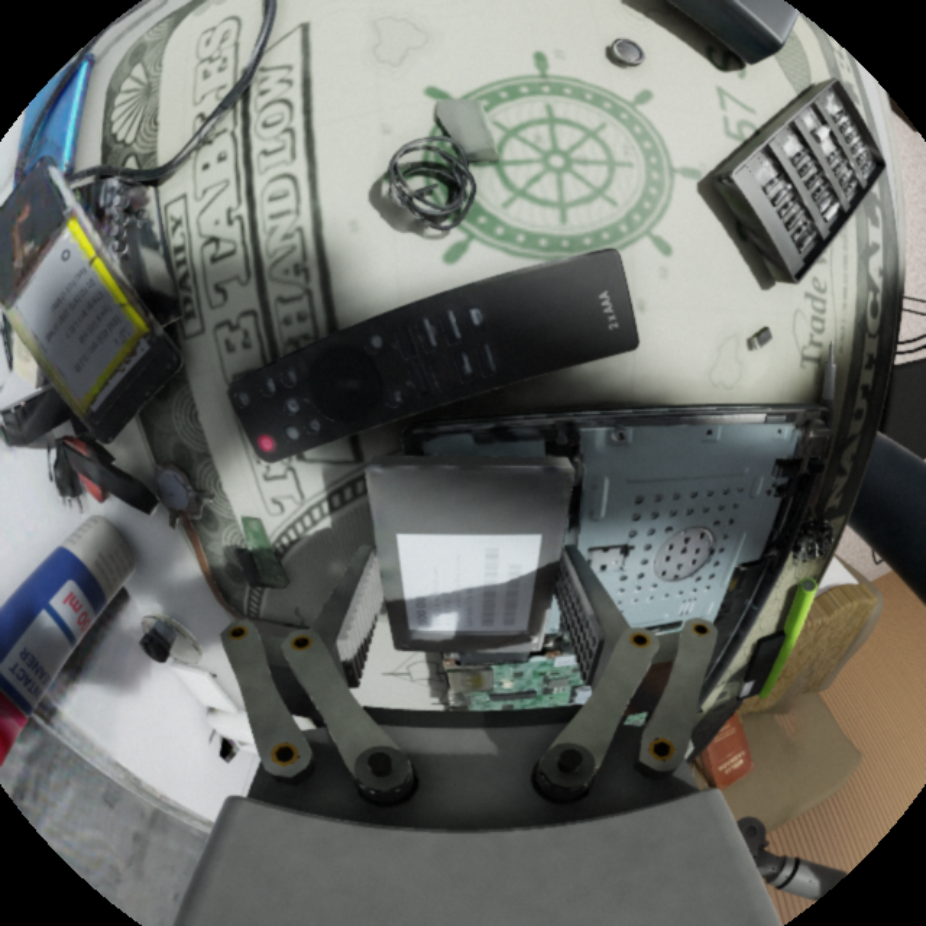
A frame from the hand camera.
Give the lateral move that would center the gripper on the screwdriver bit case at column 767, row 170. Round it.
=> Right by 6 inches.
I'm aiming for the black remote control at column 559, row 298: left or right from here?
=> Right.
To have my jaws aim straight at the screwdriver bit case, which way in my camera view: up or down?
=> Up.
